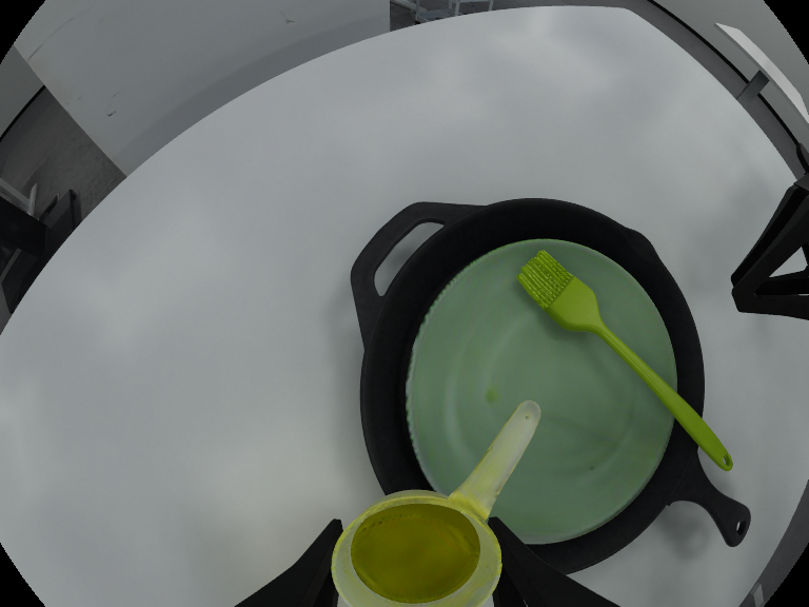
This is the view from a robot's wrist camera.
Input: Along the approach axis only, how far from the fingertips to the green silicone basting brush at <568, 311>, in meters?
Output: The approach-axis offset between the TCP and the green silicone basting brush at <568, 311> is 0.083m.
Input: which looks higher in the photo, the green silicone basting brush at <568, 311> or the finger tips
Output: In the photo, the green silicone basting brush at <568, 311> appears higher than the finger tips.
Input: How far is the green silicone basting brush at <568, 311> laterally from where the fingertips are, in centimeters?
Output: The lateral move that lines the hand up with the green silicone basting brush at <568, 311> is 9.0cm right.
